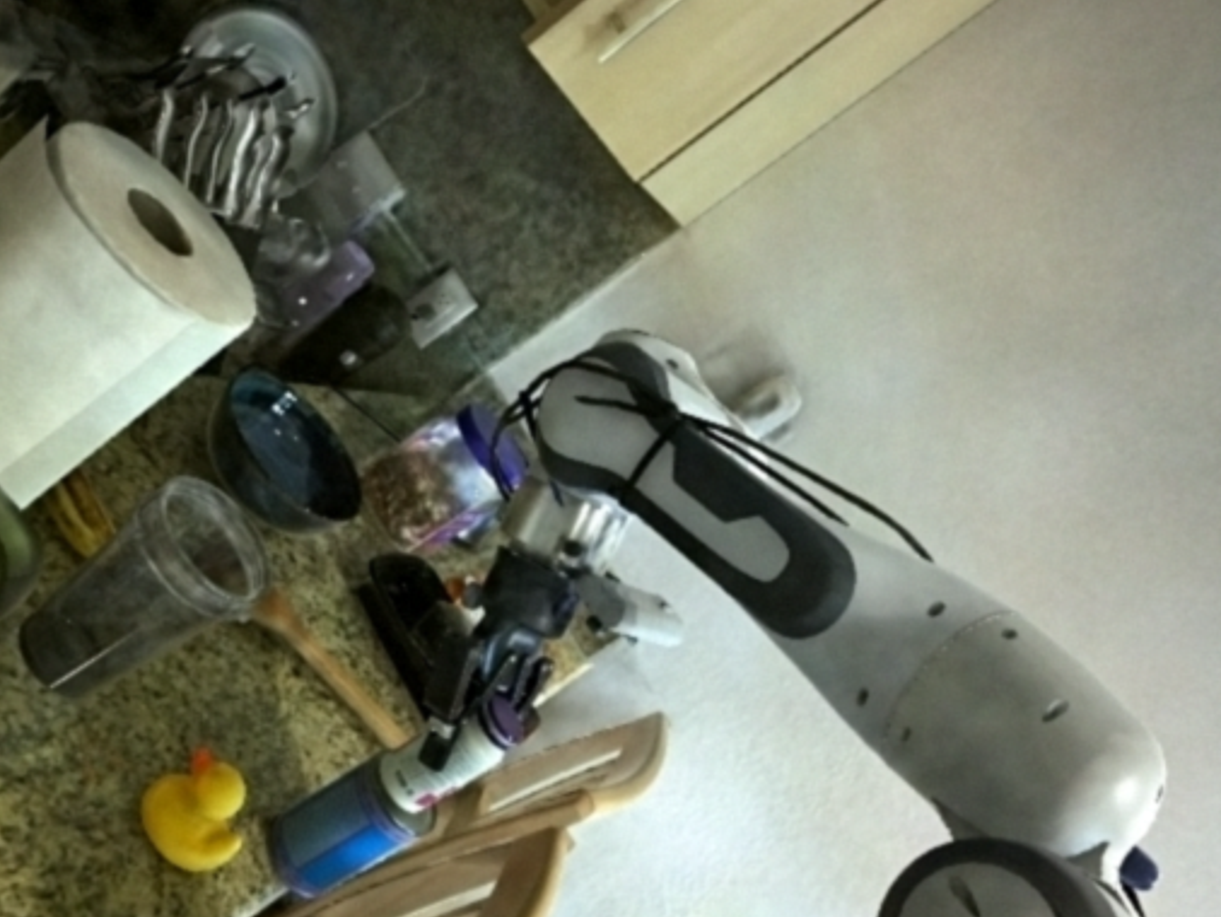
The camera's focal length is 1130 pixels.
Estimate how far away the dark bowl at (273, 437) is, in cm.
113.0
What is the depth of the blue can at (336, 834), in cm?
91.9
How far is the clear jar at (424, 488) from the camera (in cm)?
140.8
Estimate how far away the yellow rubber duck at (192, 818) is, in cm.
75.0
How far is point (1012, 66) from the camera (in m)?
1.510
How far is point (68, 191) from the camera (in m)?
0.597
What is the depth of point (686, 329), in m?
1.665
